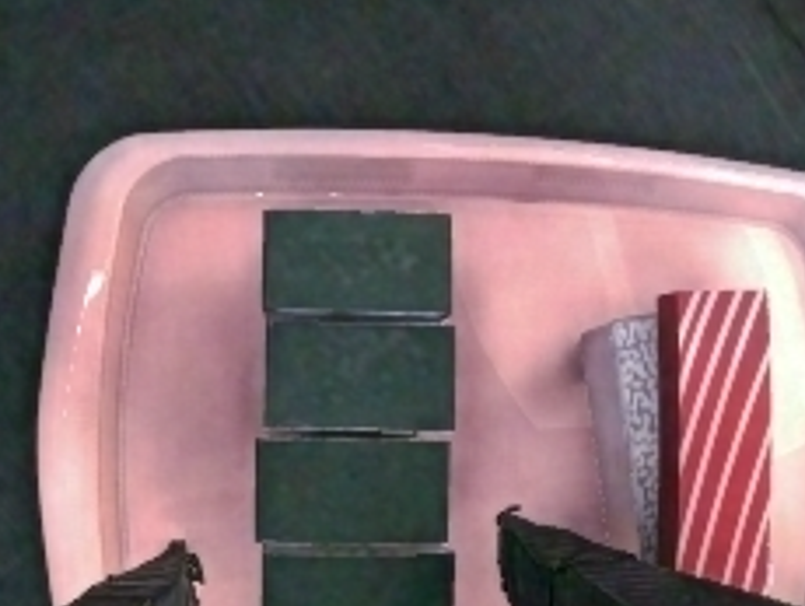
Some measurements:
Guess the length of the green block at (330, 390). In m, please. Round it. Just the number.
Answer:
0.04
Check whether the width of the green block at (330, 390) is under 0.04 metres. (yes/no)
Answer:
Yes.
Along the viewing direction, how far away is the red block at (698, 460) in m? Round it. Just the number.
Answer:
0.16
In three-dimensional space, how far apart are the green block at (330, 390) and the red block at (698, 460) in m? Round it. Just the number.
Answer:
0.08
